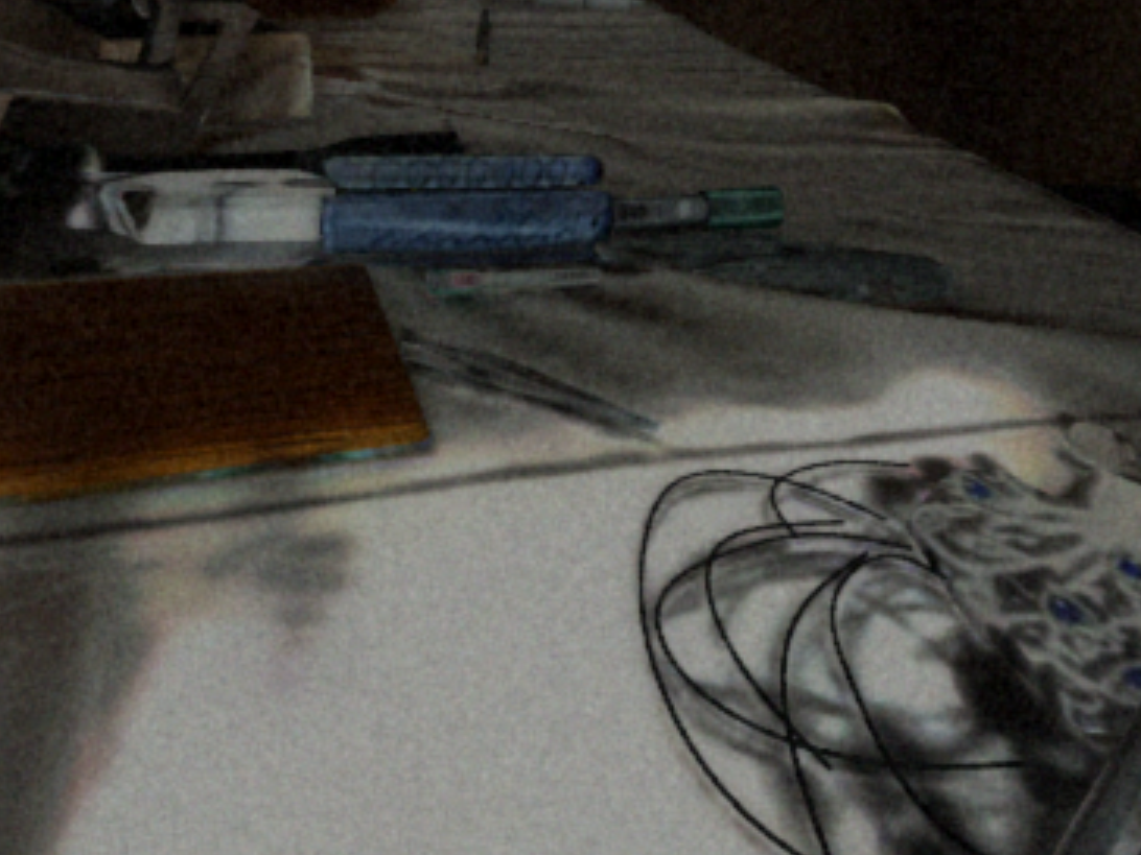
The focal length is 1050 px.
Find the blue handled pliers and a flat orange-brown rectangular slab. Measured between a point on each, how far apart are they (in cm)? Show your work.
Blue handled pliers: at (412, 208), depth ≈ 37.6 cm
Flat orange-brown rectangular slab: at (252, 393), depth ≈ 28.1 cm
Gap in the image plane ≈ 7.1 cm
Depth gap = 37.6 − 28.1 = 9.5 cm
Distance = √(gap in the image plane² + depth gap²) = √(7.1² + 9.5²) = 11.9 cm
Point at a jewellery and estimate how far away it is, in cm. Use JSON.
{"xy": [988, 537], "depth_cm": 25.1}
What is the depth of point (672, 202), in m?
0.416
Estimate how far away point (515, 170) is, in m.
0.406
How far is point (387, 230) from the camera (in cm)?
37.7
